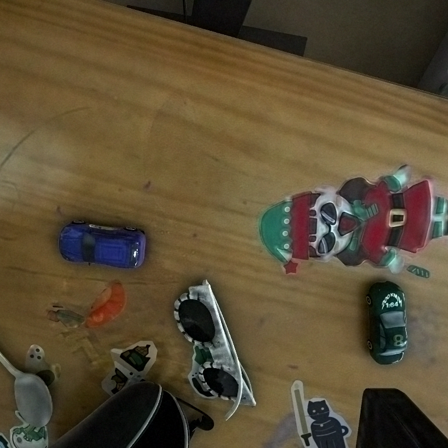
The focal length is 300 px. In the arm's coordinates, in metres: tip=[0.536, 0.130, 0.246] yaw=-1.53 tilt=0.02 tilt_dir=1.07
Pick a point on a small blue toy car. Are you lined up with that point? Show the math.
Small blue toy car: at (113, 249)
Where the gripper would land: (182, 231)
Offset right in the picture ≈ -0.052 m
Offset up in the picture ≈ -0.009 m
Picture right, in the arm's axes = (cos(yaw), sin(yaw)) = (cos(-1.53), sin(-1.53)) = (0.041, -0.999)
Picture up, in the arm's axes = (-sin(yaw), cos(yaw)) = (0.999, 0.041)
Move = offset right * picture right + offset up * picture up = -0.052 * (0.041, -0.999) + (-0.009) * (0.999, 0.041) = (-0.011, 0.052) m
Goal = tip + move = (0.536, 0.130) + (-0.011, 0.052) = (0.525, 0.182) m
Distance to move = sqrt((-0.011)^2 + 0.052^2) = 0.053 m
Lined up (within 0.02 m)? 0.053 >= 0.02, so no
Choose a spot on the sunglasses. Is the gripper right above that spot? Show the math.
Sunglasses: at (195, 319)
Where the gripper would land: (182, 231)
Offset right in the picture ≈ 0.010 m
Offset up in the picture ≈ -0.072 m
Picture right, in the arm's axes = (cos(yaw), sin(yaw)) = (cos(-1.53), sin(-1.53)) = (0.041, -0.999)
Picture up, in the arm's axes = (-sin(yaw), cos(yaw)) = (0.999, 0.041)
Move = offset right * picture right + offset up * picture up = 0.010 * (0.041, -0.999) + (-0.072) * (0.999, 0.041) = (-0.072, -0.013) m
Goal = tip + move = (0.536, 0.130) + (-0.072, -0.013) = (0.464, 0.117) m
Distance to move = sqrt((-0.072)^2 + (-0.013)^2) = 0.073 m
Lined up (within 0.02 m)? 0.073 >= 0.02, so no
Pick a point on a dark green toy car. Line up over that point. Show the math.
Dark green toy car: at (392, 300)
Where the gripper would land: (182, 231)
Offset right in the picture ≈ 0.171 m
Offset up in the picture ≈ -0.055 m
Picture right, in the arm's axes = (cos(yaw), sin(yaw)) = (cos(-1.53), sin(-1.53)) = (0.041, -0.999)
Picture up, in the arm's axes = (-sin(yaw), cos(yaw)) = (0.999, 0.041)
Move = offset right * picture right + offset up * picture up = 0.171 * (0.041, -0.999) + (-0.055) * (0.999, 0.041) = (-0.048, -0.173) m
Goal = tip + move = (0.536, 0.130) + (-0.048, -0.173) = (0.488, -0.043) m
Distance to move = sqrt((-0.048)^2 + (-0.173)^2) = 0.180 m
Lined up before the move (within 0.02 m)? 0.180 >= 0.02, so no
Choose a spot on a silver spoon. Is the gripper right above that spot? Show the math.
Silver spoon: at (32, 412)
Where the gripper would land: (182, 231)
Offset right in the picture ≈ -0.139 m
Offset up in the picture ≈ -0.168 m
Picture right, in the arm's axes = (cos(yaw), sin(yaw)) = (cos(-1.53), sin(-1.53)) = (0.041, -0.999)
Picture up, in the arm's axes = (-sin(yaw), cos(yaw)) = (0.999, 0.041)
Move = offset right * picture right + offset up * picture up = -0.139 * (0.041, -0.999) + (-0.168) * (0.999, 0.041) = (-0.174, 0.132) m
Goal = tip + move = (0.536, 0.130) + (-0.174, 0.132) = (0.362, 0.262) m
Distance to move = sqrt((-0.174)^2 + 0.132^2) = 0.218 m
Lined up (within 0.02 m)? 0.218 >= 0.02, so no
